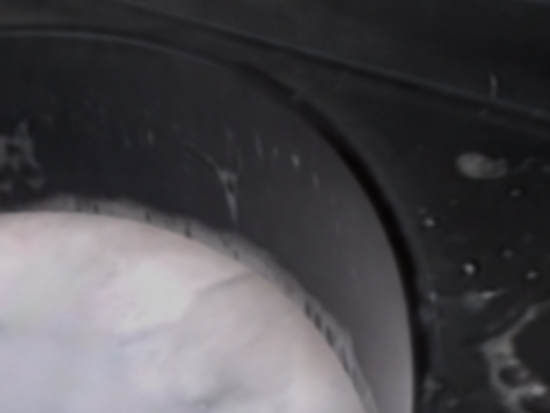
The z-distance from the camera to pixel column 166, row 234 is 46.9 cm.
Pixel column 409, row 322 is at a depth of 26.4 cm.
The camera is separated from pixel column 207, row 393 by 38.4 cm.
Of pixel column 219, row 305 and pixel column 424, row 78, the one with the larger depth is pixel column 219, row 305.
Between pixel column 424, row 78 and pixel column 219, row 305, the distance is 13.7 cm.
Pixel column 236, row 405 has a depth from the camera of 37.5 cm.
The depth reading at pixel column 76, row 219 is 49.5 cm.
